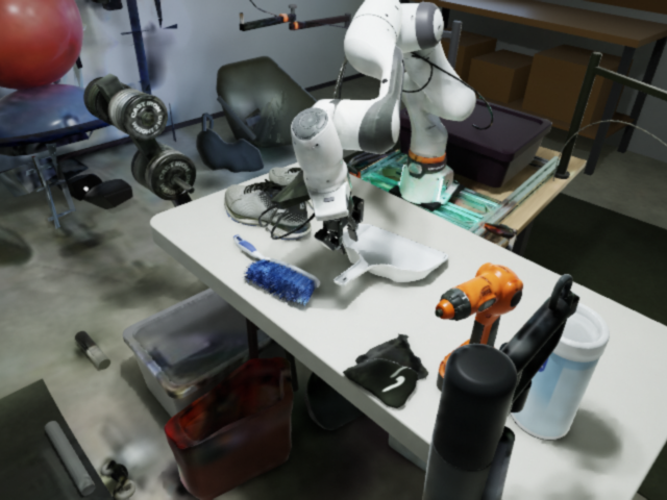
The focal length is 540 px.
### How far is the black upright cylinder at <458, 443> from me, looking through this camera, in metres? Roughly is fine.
Roughly 0.6 meters

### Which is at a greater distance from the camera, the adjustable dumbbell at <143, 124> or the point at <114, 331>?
The point at <114, 331>

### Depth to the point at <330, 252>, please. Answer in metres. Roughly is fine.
Roughly 1.3 meters

